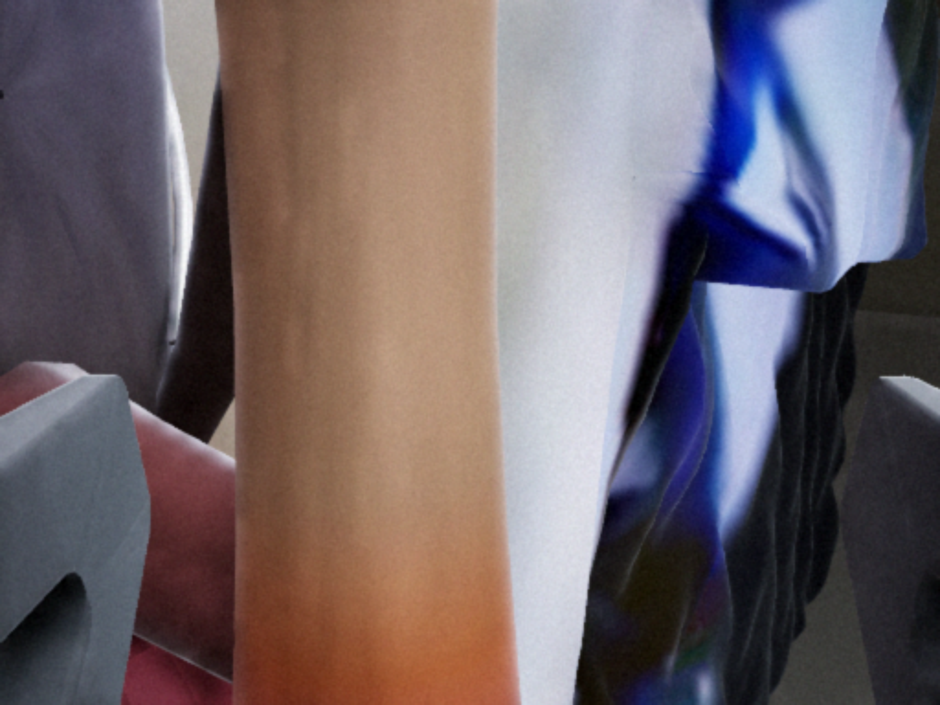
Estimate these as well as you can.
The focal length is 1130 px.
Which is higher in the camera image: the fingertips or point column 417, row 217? Point column 417, row 217
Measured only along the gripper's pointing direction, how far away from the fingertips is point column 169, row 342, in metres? Around 0.099 metres
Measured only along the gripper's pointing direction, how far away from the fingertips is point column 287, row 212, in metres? Around 0.042 metres
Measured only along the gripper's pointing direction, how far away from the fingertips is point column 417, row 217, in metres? Around 0.042 metres
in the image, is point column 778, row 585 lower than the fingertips Yes
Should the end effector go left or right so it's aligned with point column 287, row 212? Left
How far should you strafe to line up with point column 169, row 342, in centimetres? Left by 5.5 centimetres
